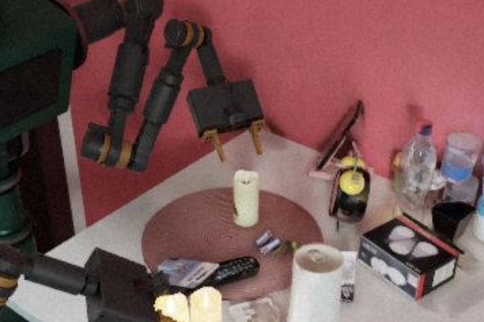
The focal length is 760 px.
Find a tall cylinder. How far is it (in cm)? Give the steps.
Location: (312, 305)
Edge pixels: (289, 303), (339, 307)
Size in pixels = √((339 - 289)² + (307 - 303)²) = 50 px
Actual size ≈ 8.0 cm
Depth = focal length · actual size / size in pixels = 760 · 8.0 / 50 = 121.6 cm
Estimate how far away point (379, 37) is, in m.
1.609
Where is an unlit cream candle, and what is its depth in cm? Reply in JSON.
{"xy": [249, 186], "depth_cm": 154.1}
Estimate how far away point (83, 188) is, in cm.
265.8
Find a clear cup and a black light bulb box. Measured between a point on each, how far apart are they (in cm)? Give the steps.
Clear cup: pixel (469, 148), depth ≈ 158.3 cm
Black light bulb box: pixel (403, 249), depth ≈ 143.6 cm
Difference in the image plane ≈ 26.5 cm
Depth difference = 158.3 - 143.6 = 14.7 cm
Distance = √(difference in the image plane² + depth difference²) = √(26.5² + 14.7²) = 30.3 cm
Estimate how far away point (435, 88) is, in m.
1.578
